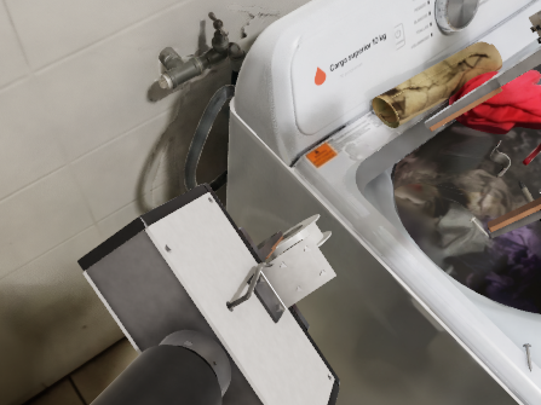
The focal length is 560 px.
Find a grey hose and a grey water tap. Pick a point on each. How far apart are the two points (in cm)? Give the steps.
Grey hose: pixel (199, 137), depth ≈ 79.1 cm
Grey water tap: pixel (185, 71), depth ≈ 83.2 cm
Gap across the image ≈ 10.7 cm
Depth gap = 83.2 - 79.1 = 4.1 cm
Total distance = √(gap across the image² + depth gap²) = √(10.7² + 4.1²) = 11.5 cm
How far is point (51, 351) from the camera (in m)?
1.358
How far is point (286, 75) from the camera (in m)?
0.651
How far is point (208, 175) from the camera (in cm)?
121.0
